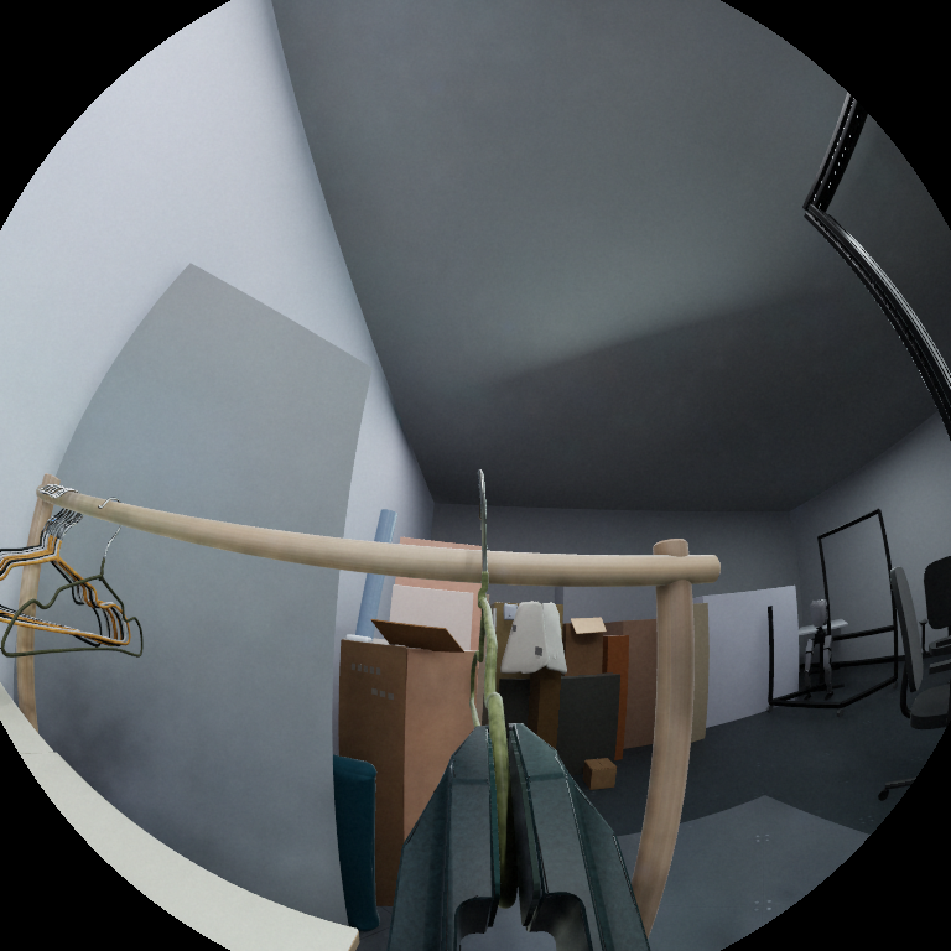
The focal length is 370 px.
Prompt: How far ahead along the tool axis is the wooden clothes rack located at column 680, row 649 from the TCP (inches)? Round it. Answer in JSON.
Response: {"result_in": 6}

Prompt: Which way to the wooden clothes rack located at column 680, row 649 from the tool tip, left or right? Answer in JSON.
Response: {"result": "right"}

